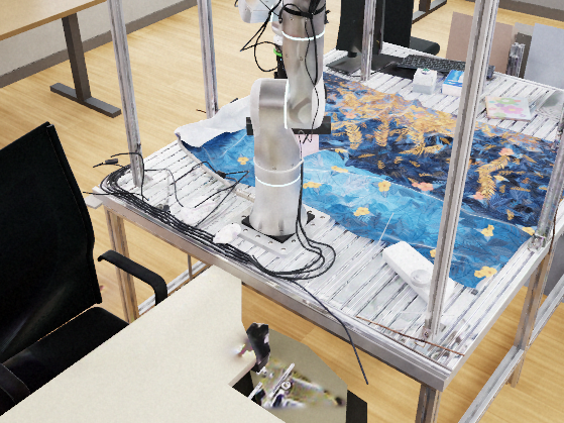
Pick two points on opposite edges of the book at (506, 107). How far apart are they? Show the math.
Real span ~ 15.0 cm
Edges: (485, 106), (529, 110)
Span in the image = sqrt((529 - 485)**2 + (110 - 106)**2) = 44 px
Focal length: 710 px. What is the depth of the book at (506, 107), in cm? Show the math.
Depth = focal length * real span / span in the image = 710 * 15.0 / 44 = 242.0 cm
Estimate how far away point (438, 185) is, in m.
2.158
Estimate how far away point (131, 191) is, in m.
2.188
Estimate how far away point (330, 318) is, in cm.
171.6
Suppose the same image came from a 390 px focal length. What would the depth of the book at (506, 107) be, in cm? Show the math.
Depth = focal length * real span / span in the image = 390 * 15.0 / 44 = 133.0 cm
